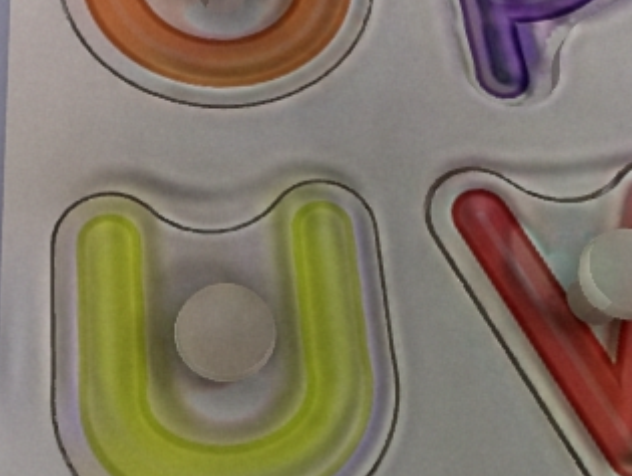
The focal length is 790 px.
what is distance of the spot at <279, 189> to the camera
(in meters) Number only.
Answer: 0.104
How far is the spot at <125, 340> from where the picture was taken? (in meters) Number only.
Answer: 0.093
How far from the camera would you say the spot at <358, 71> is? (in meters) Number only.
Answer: 0.114
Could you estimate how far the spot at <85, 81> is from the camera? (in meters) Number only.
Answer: 0.107
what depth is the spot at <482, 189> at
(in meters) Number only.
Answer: 0.109
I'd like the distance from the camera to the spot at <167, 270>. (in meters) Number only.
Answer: 0.097
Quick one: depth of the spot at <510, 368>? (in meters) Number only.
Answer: 0.098
